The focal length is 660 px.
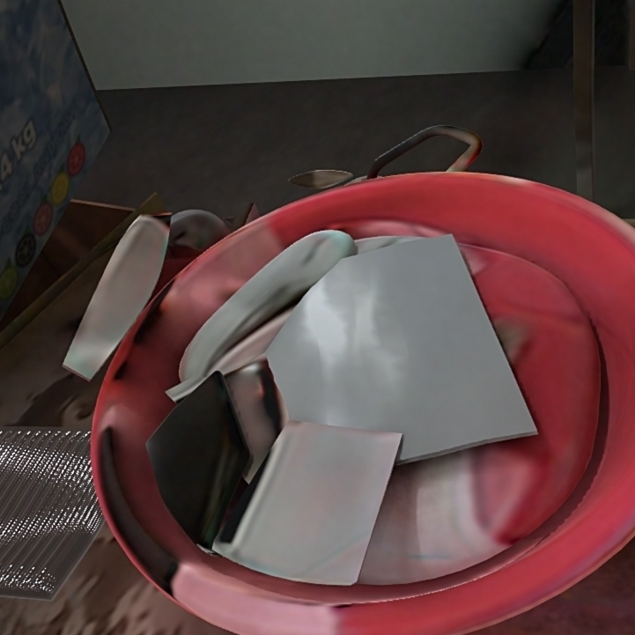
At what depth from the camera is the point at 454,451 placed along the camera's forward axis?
1.131 ft

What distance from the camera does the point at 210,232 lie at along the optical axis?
2.067ft

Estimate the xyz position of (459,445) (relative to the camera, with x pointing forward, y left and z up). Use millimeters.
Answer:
(342, -75, -68)

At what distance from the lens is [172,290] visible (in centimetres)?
49.8

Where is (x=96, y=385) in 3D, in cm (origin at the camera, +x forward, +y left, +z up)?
(62.3, 20.3, -6.3)

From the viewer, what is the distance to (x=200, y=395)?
416 millimetres

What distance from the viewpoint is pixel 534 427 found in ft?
1.121

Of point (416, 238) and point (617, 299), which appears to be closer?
point (617, 299)

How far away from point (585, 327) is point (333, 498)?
20.0 centimetres

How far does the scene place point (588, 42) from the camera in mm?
1420

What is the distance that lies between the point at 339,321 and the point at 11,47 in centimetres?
43.8

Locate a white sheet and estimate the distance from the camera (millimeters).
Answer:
(426,311), 426 millimeters

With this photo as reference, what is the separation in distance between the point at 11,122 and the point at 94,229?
1.232ft

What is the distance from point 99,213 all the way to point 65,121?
24.2 centimetres

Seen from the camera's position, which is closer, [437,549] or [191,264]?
[437,549]

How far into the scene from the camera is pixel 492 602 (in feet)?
0.849

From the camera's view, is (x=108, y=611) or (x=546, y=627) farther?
(x=108, y=611)

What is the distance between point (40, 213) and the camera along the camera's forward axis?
2.561ft

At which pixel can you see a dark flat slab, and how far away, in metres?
(189,483), 0.369 metres
